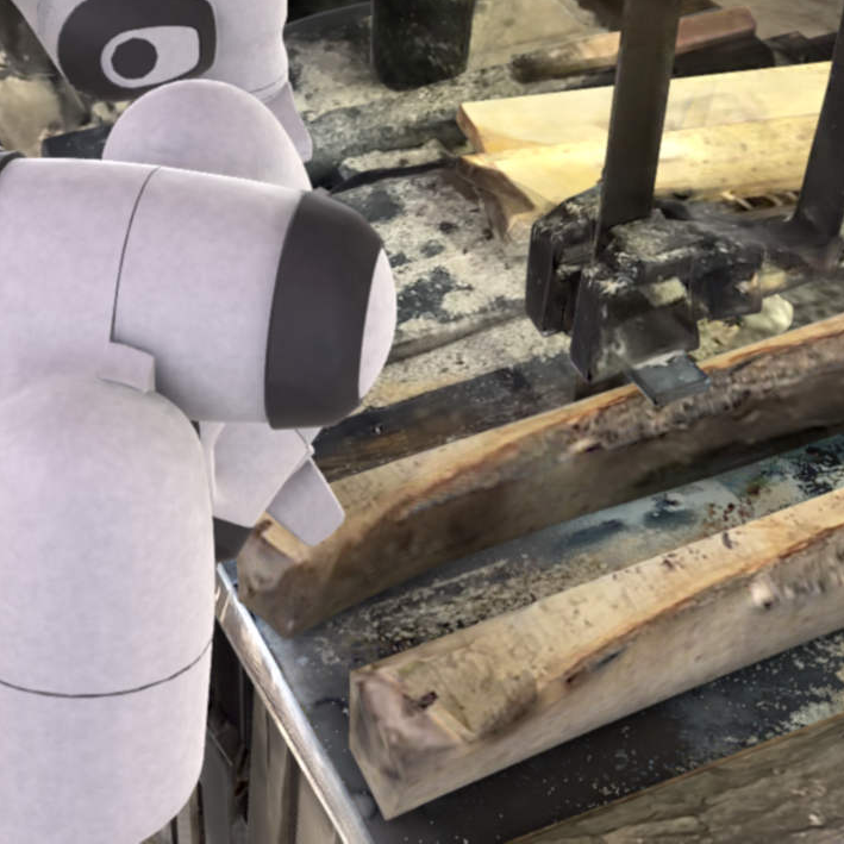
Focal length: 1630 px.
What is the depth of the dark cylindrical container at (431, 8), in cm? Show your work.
Actual span ≈ 12.5 cm
Edge pixels: (371, 11), (473, 11)
Span in the image = 473 − 371 = 102 px
Distance = focal length × actual span / span in the image = 1630 × 12.5 / 102 = 199.8 cm
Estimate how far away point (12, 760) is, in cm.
65.9
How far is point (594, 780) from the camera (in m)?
1.28
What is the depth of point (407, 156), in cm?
184.0
